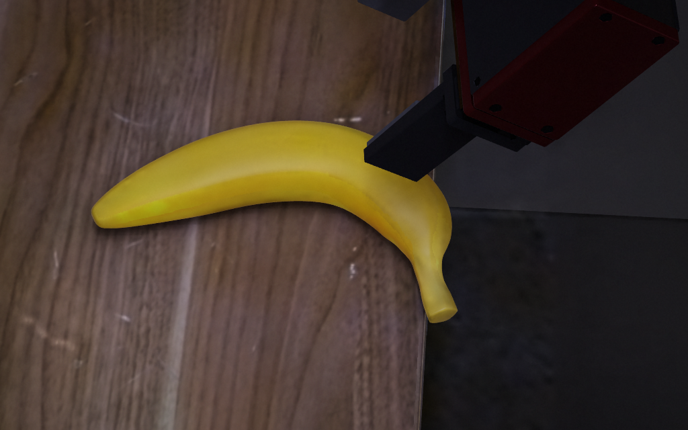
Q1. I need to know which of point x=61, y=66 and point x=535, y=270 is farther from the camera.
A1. Point x=535, y=270.

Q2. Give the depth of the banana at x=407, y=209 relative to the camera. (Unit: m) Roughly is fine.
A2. Approximately 1.2 meters.

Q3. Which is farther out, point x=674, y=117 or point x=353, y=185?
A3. Point x=674, y=117.

